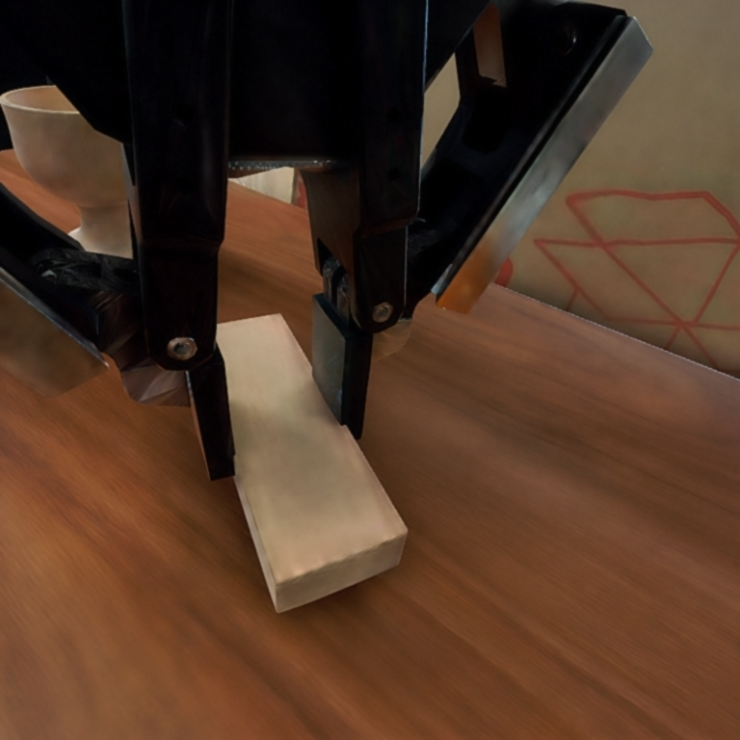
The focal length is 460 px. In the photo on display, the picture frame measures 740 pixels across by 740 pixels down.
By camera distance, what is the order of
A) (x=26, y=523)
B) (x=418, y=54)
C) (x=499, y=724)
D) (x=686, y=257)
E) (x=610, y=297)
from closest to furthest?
1. (x=418, y=54)
2. (x=499, y=724)
3. (x=26, y=523)
4. (x=686, y=257)
5. (x=610, y=297)

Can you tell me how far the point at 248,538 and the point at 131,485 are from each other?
0.124 feet

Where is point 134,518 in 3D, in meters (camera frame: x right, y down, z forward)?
(-0.062, 0.039, 0.122)

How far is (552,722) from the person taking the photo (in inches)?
3.76

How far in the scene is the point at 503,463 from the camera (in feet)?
0.485

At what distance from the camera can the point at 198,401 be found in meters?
0.096

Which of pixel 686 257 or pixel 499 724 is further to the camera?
pixel 686 257

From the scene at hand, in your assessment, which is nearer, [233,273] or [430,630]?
[430,630]

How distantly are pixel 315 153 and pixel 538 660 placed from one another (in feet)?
0.375

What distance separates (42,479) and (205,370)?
2.94 inches

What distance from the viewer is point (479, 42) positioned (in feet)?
0.294

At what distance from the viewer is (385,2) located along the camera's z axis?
61mm

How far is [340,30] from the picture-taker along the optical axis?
66 millimetres

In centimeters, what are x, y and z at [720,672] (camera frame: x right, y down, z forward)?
(8.0, 6.9, 10.6)

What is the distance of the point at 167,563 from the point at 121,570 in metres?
0.010

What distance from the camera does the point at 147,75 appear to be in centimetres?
5.4

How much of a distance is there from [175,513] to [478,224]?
0.343 feet

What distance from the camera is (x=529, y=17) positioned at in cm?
7.9

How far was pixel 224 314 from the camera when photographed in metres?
0.198

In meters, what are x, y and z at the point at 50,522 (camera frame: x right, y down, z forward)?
(-0.082, 0.039, 0.119)

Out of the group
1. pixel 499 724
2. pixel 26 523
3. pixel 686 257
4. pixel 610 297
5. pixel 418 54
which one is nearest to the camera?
pixel 418 54

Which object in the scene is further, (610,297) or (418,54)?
(610,297)
